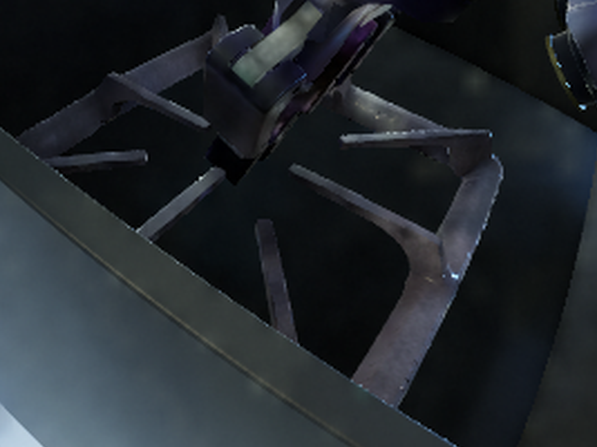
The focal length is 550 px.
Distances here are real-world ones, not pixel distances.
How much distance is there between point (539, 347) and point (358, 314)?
6.14 inches

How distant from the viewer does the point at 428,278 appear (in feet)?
0.824

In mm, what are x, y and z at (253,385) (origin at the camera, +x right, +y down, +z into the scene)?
(-7, 25, 83)

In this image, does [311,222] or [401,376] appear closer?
[401,376]

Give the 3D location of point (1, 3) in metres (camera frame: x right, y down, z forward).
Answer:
(-0.215, -0.160, 0.336)

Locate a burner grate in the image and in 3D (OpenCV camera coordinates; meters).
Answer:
[452, 148], at (0.093, -0.043, 0.318)

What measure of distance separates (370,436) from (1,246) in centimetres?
9.5

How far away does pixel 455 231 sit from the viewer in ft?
0.922

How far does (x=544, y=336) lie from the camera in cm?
41.9

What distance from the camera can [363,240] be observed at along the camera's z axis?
1.480 ft

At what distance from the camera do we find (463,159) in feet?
1.073

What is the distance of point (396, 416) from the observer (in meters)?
0.082

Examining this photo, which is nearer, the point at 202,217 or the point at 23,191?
the point at 23,191

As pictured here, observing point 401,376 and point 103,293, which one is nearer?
point 103,293

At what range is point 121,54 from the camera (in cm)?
48.9

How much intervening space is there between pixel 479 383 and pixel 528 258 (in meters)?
0.155

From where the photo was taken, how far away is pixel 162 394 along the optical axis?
0.354ft

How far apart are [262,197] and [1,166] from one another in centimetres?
36.2
